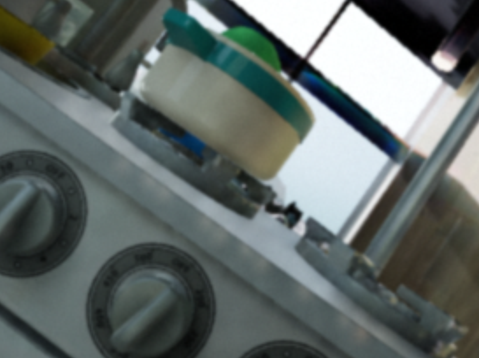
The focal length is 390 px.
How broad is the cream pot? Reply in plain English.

Maybe 60 mm.

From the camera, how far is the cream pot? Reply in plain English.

About 236 mm.

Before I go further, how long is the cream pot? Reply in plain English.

It measures roughly 110 mm.

